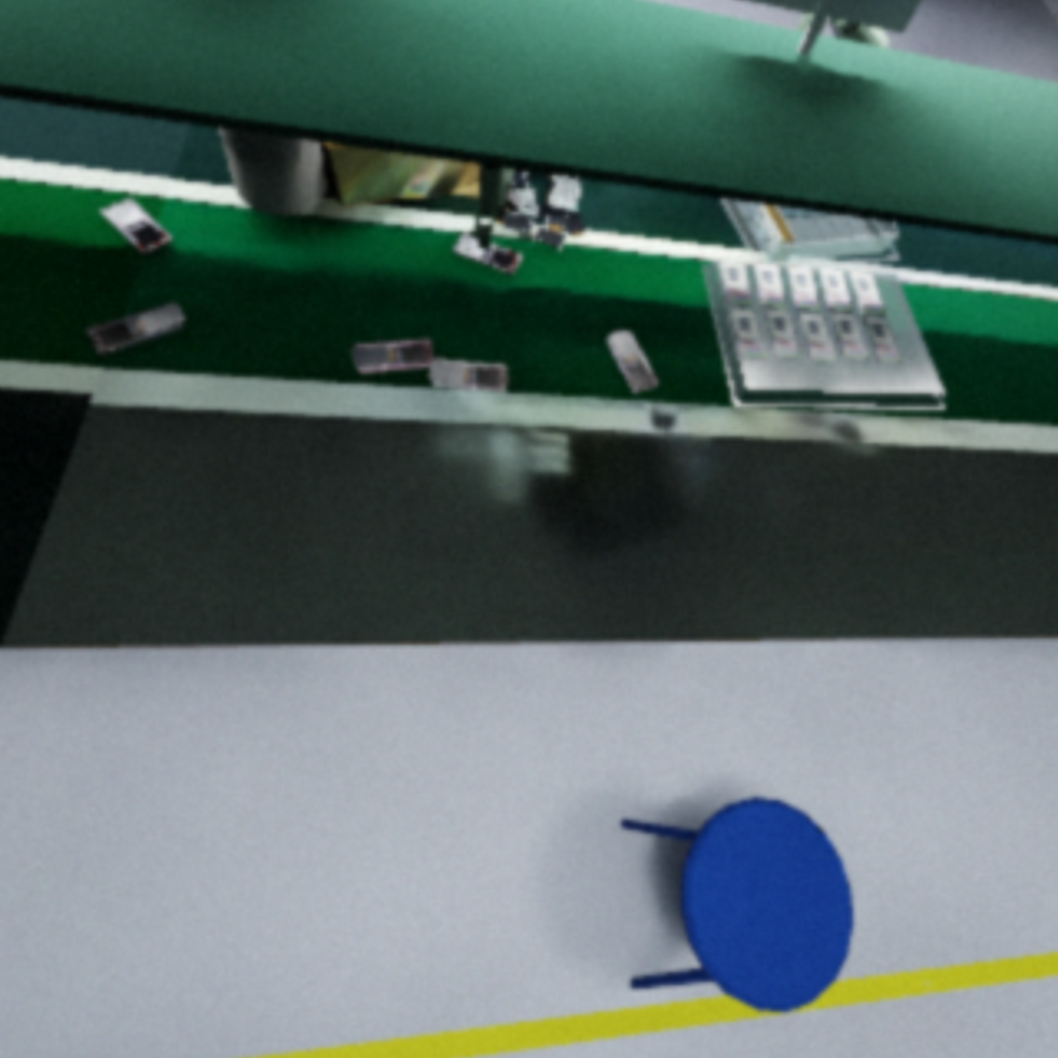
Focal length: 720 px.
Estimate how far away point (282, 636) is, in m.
1.039
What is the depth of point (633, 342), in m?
1.458
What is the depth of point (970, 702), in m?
2.051
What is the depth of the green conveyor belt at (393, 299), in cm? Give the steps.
Actual span: about 109.0 cm
Opposite edges: (135, 284), (713, 319)
Span in the image = sqrt((713 - 135)^2 + (319 - 284)^2) = 579 px
Depth = focal length * actual span / span in the image = 720 * 109.0 / 579 = 135.5 cm
